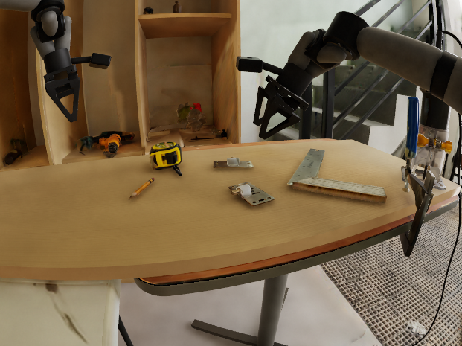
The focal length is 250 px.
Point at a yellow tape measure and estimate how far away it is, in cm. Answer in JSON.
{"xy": [170, 158], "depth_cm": 46.2}
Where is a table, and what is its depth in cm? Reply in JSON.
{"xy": [209, 280], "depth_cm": 22.5}
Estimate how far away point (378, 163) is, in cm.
49.5
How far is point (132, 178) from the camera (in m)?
0.425
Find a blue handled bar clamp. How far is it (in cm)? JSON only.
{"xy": [411, 151], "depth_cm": 33.1}
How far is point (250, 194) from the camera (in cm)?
34.7
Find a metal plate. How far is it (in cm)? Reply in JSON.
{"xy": [248, 192], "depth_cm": 34.5}
